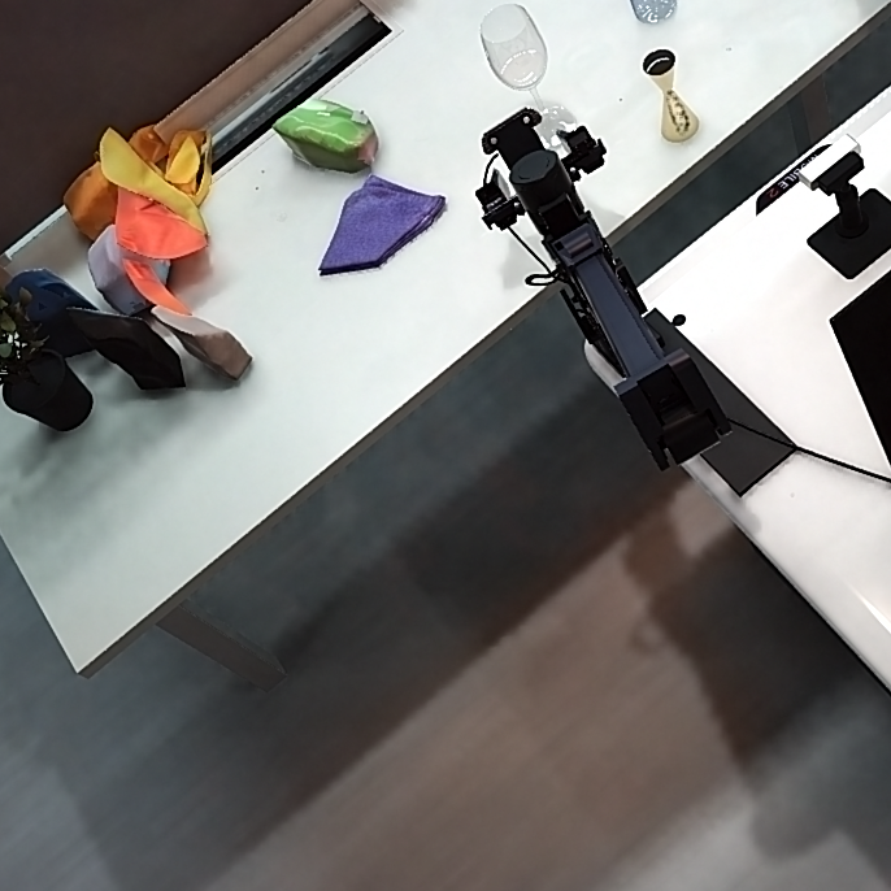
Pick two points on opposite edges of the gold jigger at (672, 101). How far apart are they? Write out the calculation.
Real size ≈ 12.9 cm
Edges: (657, 49), (684, 141)
Size in the image = √((684 − 657)² + (141 − 49)²) = 96 px
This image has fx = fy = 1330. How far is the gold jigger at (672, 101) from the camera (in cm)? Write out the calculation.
Distance = focal length × real size ÷ size in the image = 1330 × 12.9 ÷ 96 = 178.7 cm
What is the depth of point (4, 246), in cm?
202.0
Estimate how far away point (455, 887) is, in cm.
220.5
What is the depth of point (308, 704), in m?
2.429
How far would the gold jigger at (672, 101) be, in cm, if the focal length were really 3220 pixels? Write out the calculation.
Distance = focal length × real size ÷ size in the image = 3220 × 12.9 ÷ 96 = 432.7 cm
